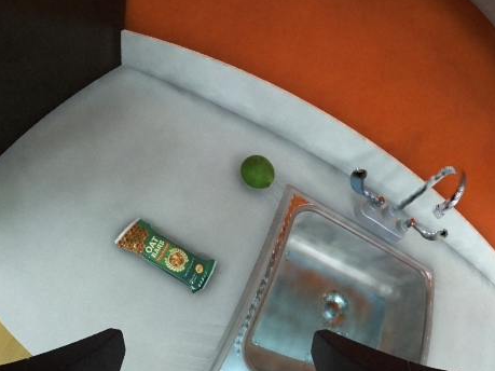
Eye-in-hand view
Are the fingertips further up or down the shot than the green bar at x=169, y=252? down
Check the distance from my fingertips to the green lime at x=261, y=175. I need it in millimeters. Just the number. 334
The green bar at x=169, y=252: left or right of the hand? left
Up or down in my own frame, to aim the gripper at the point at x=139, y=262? down
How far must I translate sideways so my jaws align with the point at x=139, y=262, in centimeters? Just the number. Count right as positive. -11.4
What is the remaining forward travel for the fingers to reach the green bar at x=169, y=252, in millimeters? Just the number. 242
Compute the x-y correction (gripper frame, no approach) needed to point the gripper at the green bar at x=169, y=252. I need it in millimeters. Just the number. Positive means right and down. (-68, 34)
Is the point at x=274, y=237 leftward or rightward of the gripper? right
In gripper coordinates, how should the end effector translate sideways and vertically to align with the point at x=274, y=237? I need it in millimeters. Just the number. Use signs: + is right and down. (89, 28)
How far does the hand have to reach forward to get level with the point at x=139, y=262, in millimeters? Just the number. 247
